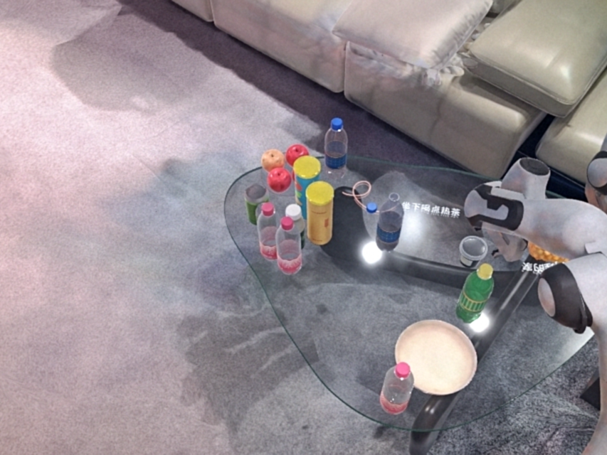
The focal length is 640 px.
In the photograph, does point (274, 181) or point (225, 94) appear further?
point (225, 94)

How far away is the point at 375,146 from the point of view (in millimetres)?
2476

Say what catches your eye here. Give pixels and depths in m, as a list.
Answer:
- cream plate (446, 349): 1.603 m
- clear bottle (393, 404): 1.446 m
- yellow chips can (322, 229): 1.726 m
- green soda bottle (472, 288): 1.505 m

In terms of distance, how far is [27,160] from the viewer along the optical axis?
8.165ft

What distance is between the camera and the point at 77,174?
8.010 feet

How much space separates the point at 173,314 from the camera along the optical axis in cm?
209.7

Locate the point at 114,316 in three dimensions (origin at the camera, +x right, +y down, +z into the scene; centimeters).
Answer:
(-62.7, 29.4, 209.9)

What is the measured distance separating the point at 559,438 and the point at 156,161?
1.68m

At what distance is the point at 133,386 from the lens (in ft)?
6.44

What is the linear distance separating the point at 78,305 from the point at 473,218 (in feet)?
4.44

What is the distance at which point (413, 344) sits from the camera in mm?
1612

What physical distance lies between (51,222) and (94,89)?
0.69 m

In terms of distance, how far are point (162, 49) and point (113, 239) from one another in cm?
100.9

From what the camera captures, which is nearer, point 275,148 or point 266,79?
point 275,148

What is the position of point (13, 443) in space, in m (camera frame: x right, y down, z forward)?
(-0.863, 0.644, 1.873)

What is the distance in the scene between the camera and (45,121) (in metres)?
2.60

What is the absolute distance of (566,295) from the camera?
41.55 inches

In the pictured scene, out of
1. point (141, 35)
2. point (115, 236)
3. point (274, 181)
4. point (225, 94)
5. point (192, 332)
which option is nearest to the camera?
point (274, 181)
